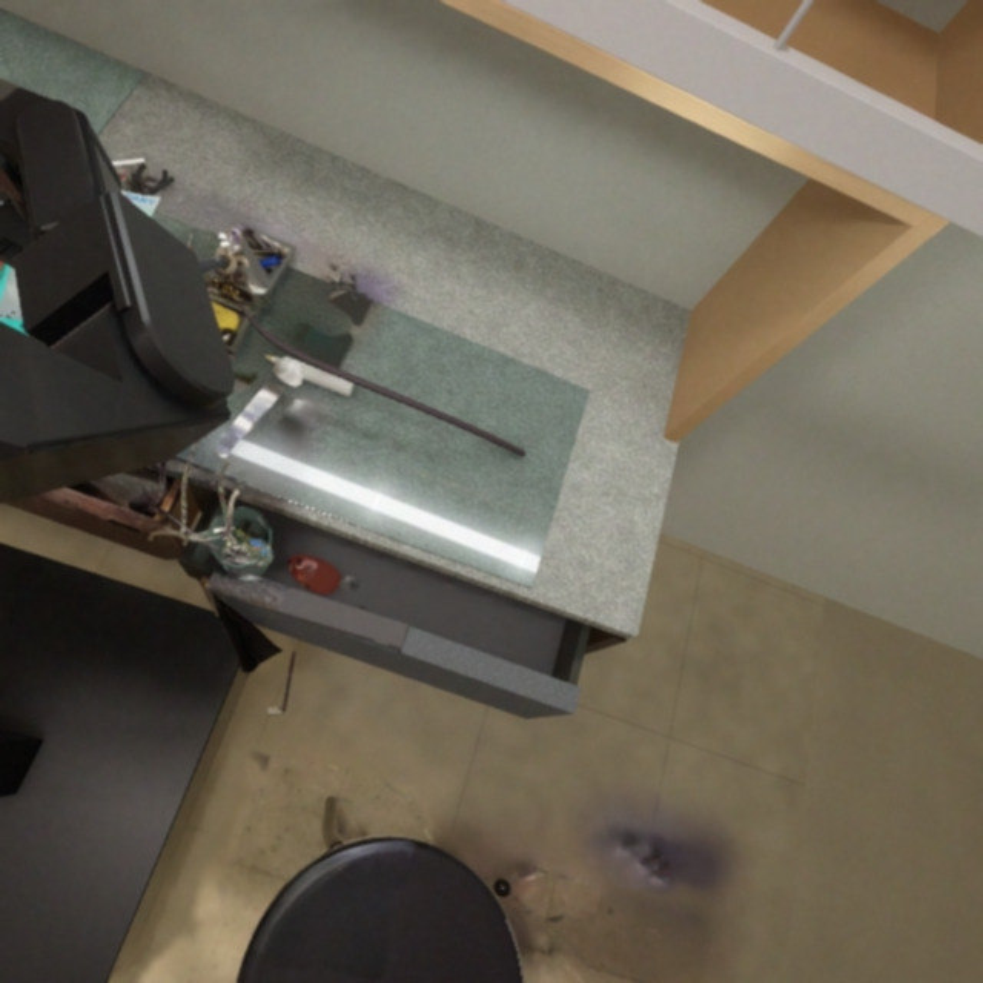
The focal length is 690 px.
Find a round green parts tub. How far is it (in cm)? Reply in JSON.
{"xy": [244, 513], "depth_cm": 81.6}
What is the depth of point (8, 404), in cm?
31.2
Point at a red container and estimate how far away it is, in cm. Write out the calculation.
Location: (300, 569)
Edge pixels: (287, 560), (337, 585)
Size in the image = sqrt((337 - 287)**2 + (585 - 560)**2) = 56 px
Actual size ~ 7.2 cm
Distance from the camera = focal length * actual size / size in the image = 690 * 7.2 / 56 = 88.7 cm
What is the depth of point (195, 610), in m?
1.184
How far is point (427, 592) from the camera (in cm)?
93.1
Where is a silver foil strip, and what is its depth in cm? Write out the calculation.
Location: (255, 415)
Edge pixels: (218, 455), (276, 385)
Size in the image = sqrt((276 - 218)**2 + (455 - 385)**2) = 91 px
Actual size ~ 10.7 cm
Distance from the camera = focal length * actual size / size in the image = 690 * 10.7 / 91 = 81.1 cm
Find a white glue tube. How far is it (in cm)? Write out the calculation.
Location: (297, 374)
Edge pixels: (275, 365), (350, 395)
Size in the image = sqrt((350 - 275)**2 + (395 - 365)**2) = 81 px
Actual size ~ 9.4 cm
Distance from the camera = focal length * actual size / size in the image = 690 * 9.4 / 81 = 80.1 cm
